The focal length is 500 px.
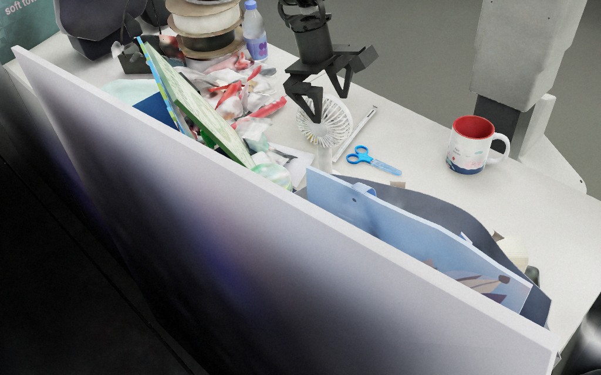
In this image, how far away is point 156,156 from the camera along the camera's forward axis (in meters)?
0.805

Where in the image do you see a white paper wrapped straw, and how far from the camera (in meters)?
(365, 119), 1.169 meters

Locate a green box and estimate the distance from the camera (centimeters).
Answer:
[191, 107], 82.6 centimeters

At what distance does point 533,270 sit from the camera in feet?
2.725

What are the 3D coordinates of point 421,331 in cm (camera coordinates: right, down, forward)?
(12.4, 14.8, 51.2)

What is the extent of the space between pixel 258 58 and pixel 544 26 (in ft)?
2.353

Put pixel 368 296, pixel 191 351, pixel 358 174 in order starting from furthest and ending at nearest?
pixel 191 351 → pixel 358 174 → pixel 368 296

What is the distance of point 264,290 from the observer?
0.784 meters

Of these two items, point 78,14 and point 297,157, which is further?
point 78,14

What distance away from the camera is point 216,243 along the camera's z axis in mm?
827

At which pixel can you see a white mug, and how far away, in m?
[465, 130], 1.046 m

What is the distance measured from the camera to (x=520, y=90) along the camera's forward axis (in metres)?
1.230

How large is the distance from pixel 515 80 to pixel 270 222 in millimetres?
878

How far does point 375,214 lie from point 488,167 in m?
0.564

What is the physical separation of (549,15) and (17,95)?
5.100 ft

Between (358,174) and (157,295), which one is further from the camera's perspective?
(157,295)

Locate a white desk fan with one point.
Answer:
(333, 127)

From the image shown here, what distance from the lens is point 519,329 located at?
0.406 metres

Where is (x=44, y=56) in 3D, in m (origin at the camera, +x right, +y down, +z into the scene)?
(-0.767, -0.394, 1.495)

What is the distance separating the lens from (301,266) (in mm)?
636

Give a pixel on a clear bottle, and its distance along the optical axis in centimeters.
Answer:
(256, 24), 132.9 centimeters

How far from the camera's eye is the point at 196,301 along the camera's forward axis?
3.822ft
